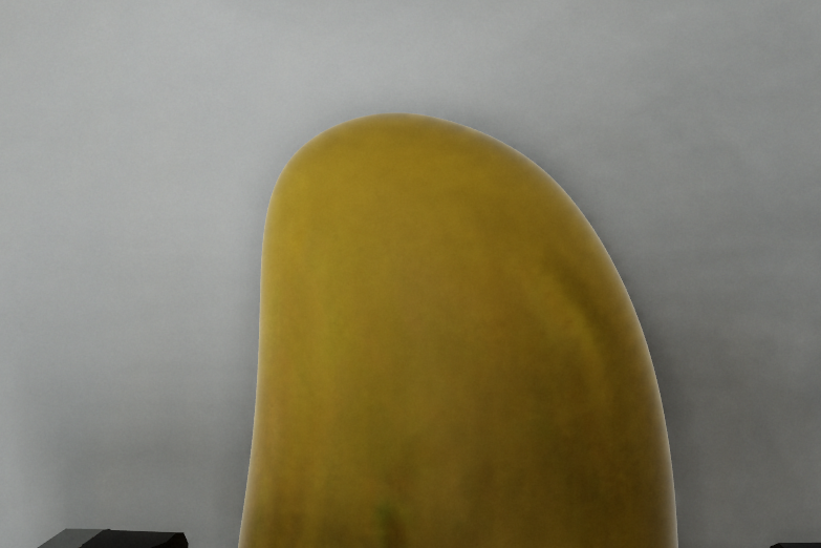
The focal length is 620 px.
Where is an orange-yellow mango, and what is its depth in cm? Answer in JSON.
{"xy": [474, 431], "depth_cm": 6.9}
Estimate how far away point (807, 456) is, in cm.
12.0
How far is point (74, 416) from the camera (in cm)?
11.7
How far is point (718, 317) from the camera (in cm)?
11.9
